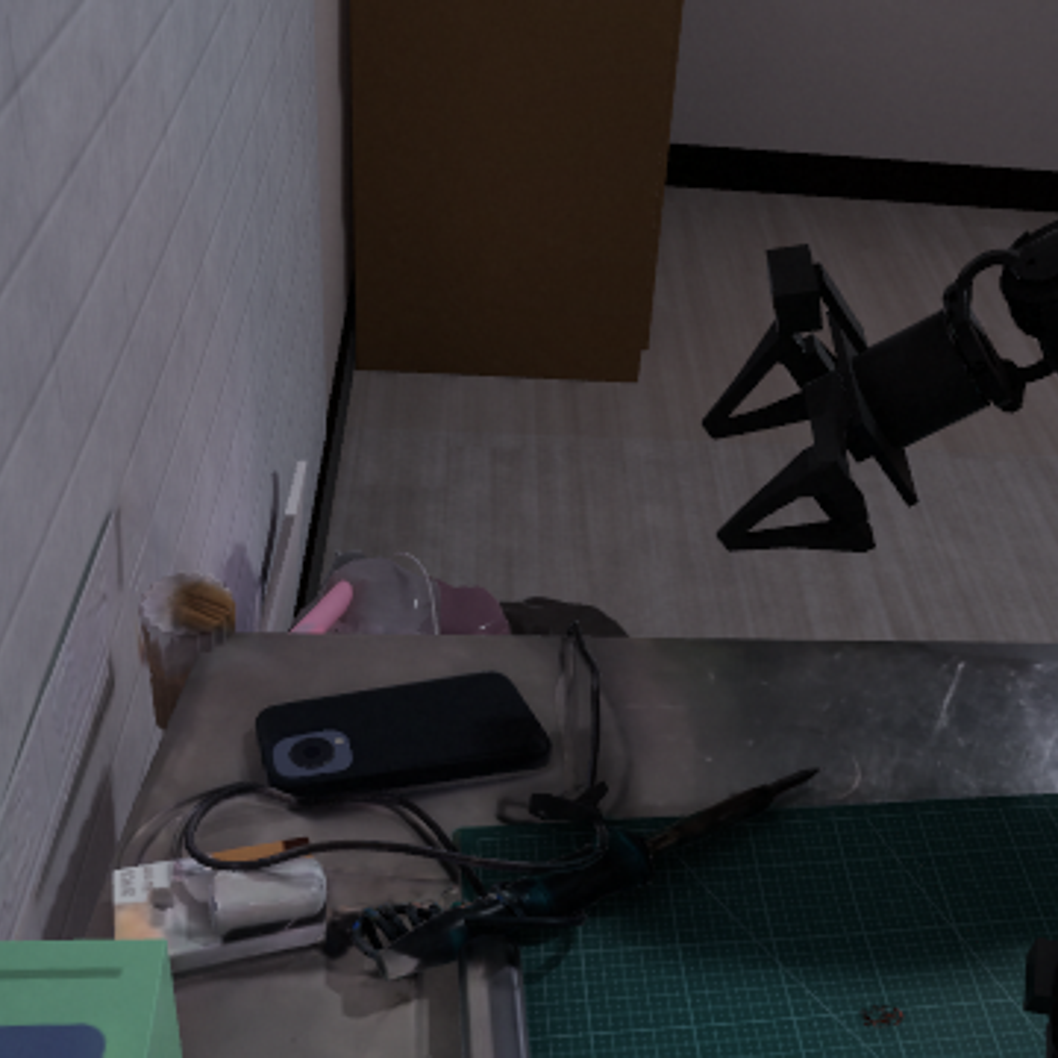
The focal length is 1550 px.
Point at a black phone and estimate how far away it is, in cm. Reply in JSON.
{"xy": [418, 750], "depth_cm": 91.1}
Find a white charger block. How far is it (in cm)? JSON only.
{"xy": [271, 906], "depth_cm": 77.3}
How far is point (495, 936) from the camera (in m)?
0.78
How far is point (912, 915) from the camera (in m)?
0.86
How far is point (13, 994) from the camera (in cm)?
63.1
